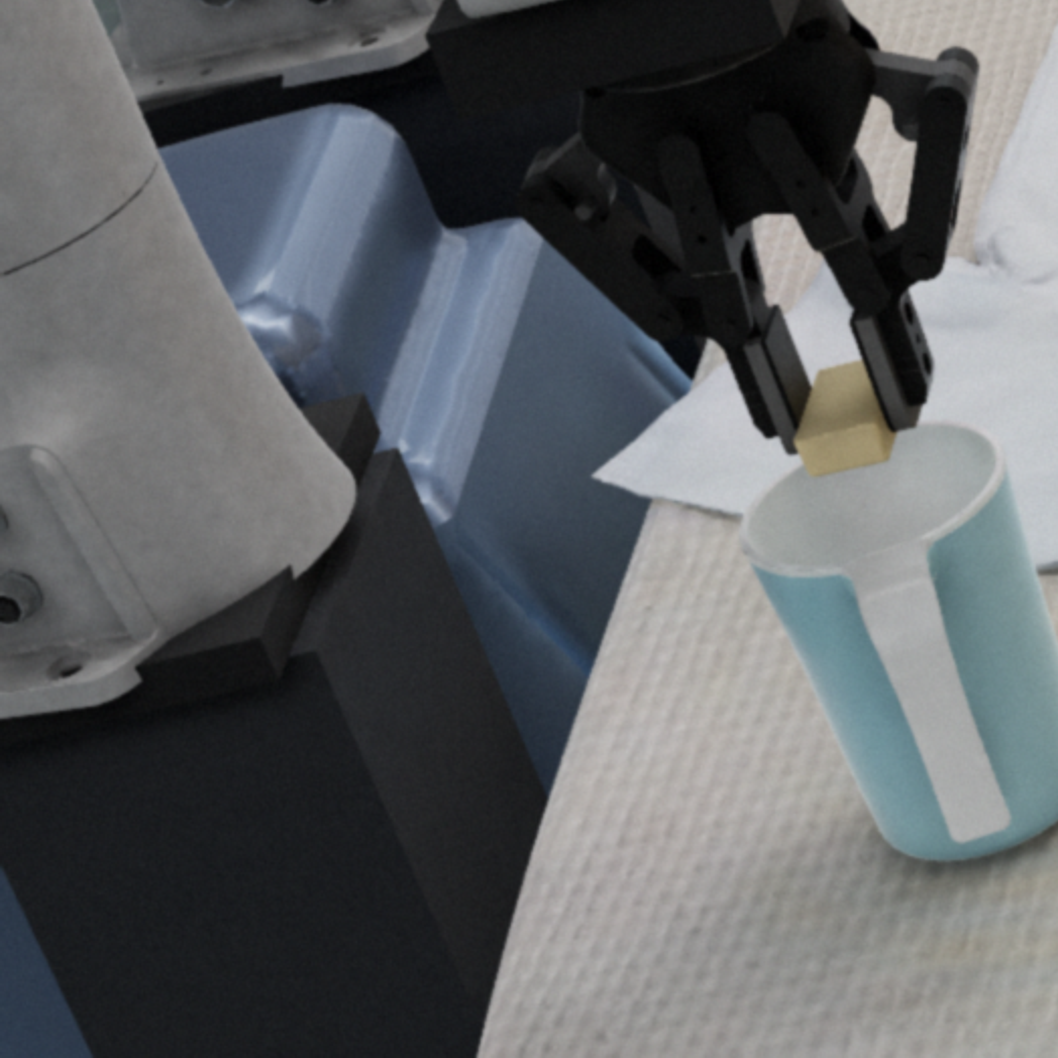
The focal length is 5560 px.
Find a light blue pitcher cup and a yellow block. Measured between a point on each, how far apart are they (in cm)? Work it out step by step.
Light blue pitcher cup: pixel (911, 614), depth ≈ 150.2 cm
Yellow block: pixel (847, 412), depth ≈ 153.2 cm
Gap across the image ≈ 5.8 cm
Depth gap = 153.2 - 150.2 = 3.0 cm
Distance = √(gap across the image² + depth gap²) = √(5.8² + 3.0²) = 6.5 cm
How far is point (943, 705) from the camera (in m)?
1.51
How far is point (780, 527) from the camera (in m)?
1.59
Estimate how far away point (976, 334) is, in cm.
187.3
